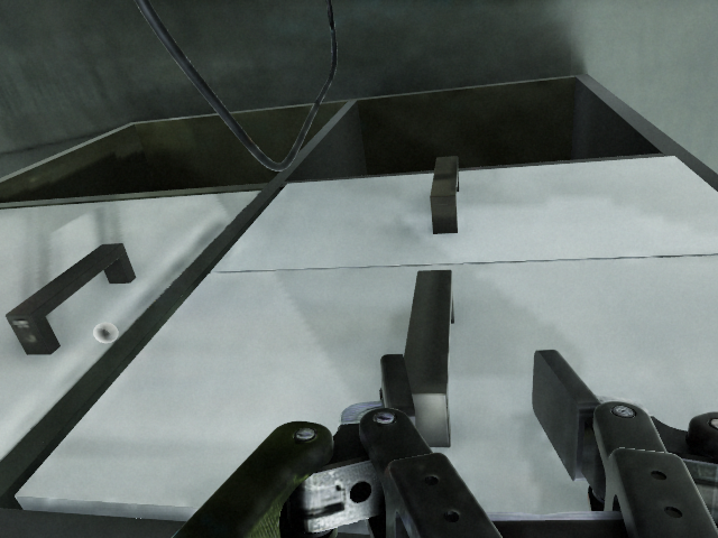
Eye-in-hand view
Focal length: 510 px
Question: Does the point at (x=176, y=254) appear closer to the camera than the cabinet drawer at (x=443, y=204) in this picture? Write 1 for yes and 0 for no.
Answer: 0

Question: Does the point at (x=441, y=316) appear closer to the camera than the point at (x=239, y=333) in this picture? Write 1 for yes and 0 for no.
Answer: 1

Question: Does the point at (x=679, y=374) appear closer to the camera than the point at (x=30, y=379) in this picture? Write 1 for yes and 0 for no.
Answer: 1

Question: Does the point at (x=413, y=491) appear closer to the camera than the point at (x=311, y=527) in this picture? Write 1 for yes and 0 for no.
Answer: 1

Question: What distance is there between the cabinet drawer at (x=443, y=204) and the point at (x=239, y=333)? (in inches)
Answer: 5.8 inches

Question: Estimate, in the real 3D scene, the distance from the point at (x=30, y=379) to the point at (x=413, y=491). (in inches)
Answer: 9.5 inches

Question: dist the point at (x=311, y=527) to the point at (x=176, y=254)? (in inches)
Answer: 11.4 inches

